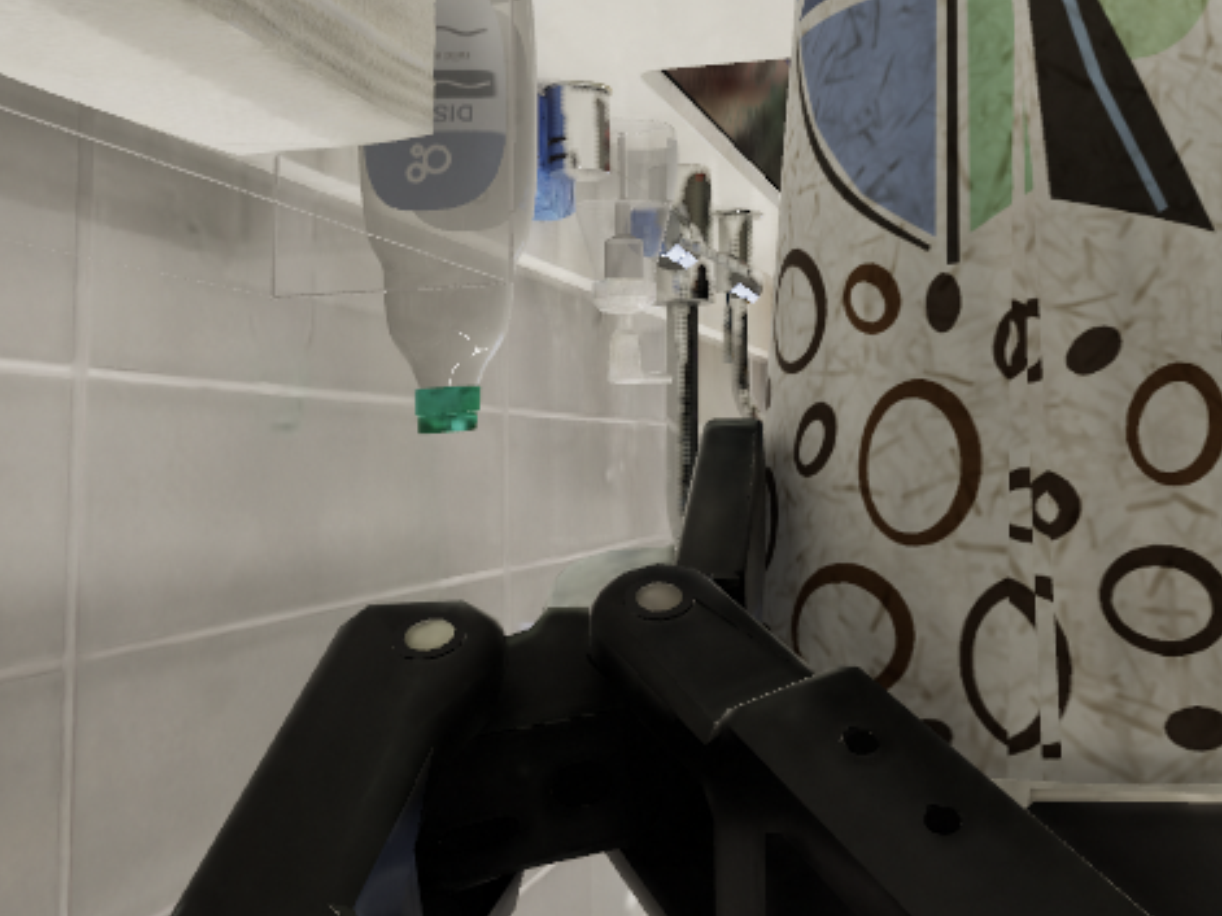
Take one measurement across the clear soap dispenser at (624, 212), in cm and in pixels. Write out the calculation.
Real span ≈ 18.4 cm
Edges: (619, 383), (628, 119)
Span in pixels = √((628 - 619)² + (383 - 119)²) = 264 px
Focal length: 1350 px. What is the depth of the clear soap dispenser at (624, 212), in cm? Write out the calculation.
Distance = focal length × real span / span in pixels = 1350 × 18.4 / 264 = 94.1 cm
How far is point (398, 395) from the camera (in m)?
0.743
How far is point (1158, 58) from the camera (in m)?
0.142
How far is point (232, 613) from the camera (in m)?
0.580
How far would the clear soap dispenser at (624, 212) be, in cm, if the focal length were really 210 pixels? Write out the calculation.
Distance = focal length × real span / span in pixels = 210 × 18.4 / 264 = 14.6 cm
